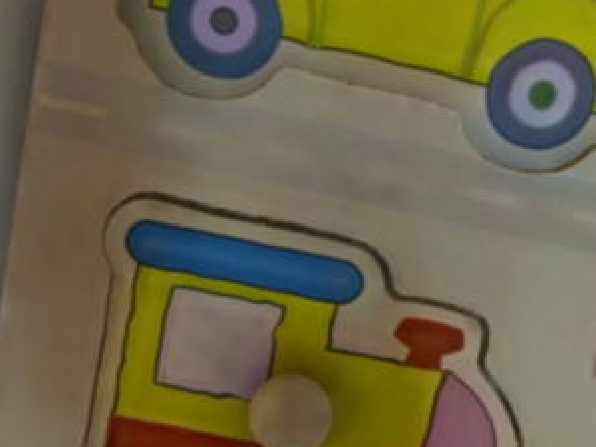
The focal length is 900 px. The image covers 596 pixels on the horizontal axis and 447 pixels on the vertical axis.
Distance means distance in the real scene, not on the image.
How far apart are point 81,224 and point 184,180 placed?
0.017 metres

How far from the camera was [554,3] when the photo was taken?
13.1 centimetres

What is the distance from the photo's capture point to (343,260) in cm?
13.5

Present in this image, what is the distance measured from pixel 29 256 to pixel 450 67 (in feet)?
0.225

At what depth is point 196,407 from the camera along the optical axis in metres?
0.140

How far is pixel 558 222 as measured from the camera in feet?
0.444

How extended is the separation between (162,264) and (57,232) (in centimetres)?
1.6

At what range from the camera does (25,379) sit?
0.456 ft

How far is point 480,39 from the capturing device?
13.2 cm

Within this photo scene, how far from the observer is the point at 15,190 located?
0.456 ft

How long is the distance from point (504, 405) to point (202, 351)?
50 mm

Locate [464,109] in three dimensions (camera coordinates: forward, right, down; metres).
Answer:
(0.134, 0.025, -0.017)

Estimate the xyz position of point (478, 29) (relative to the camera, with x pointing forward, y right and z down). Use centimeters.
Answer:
(13.2, 2.6, -2.8)

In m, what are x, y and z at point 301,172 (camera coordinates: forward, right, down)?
(0.133, 0.000, -0.007)

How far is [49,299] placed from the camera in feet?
0.447

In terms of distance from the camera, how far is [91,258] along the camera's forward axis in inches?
5.31
